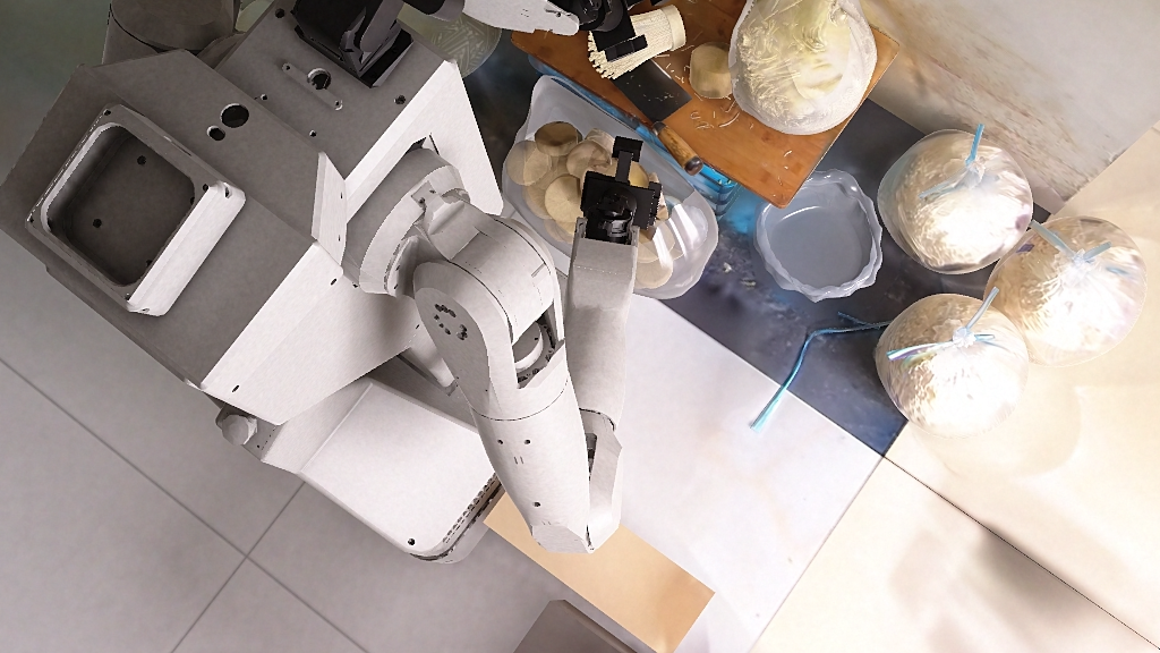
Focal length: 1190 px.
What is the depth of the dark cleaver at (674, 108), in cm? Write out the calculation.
Real size ≈ 8.6 cm
Edge pixels: (652, 126), (690, 95)
Size in the image = √((690 − 652)² + (126 − 95)²) = 49 px
Depth = focal length × real size ÷ size in the image = 1190 × 8.6 ÷ 49 = 208.9 cm
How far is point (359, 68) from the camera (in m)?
1.08
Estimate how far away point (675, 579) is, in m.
1.71
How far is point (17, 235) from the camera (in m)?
1.01
